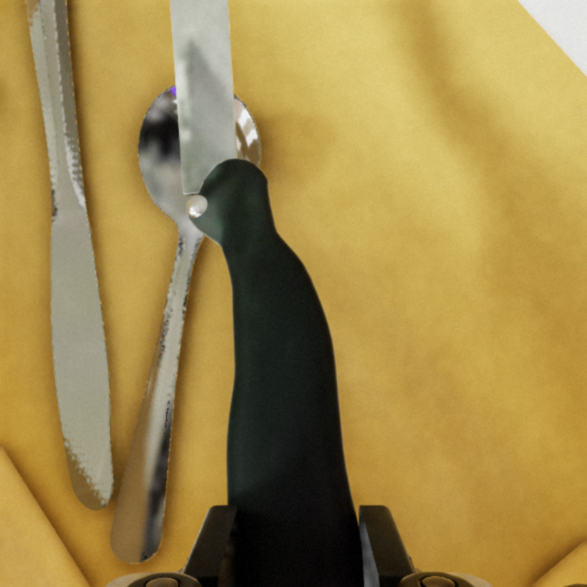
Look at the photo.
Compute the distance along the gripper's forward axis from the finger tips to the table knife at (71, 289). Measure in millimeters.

78 millimeters.

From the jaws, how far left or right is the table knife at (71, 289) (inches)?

3.0 inches left, approximately.

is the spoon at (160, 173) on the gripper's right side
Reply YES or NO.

NO

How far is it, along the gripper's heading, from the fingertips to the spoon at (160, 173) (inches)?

Still 3.3 inches.

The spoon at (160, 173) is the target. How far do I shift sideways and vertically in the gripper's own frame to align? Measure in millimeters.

You'd move 47 millimeters left and 98 millimeters up.

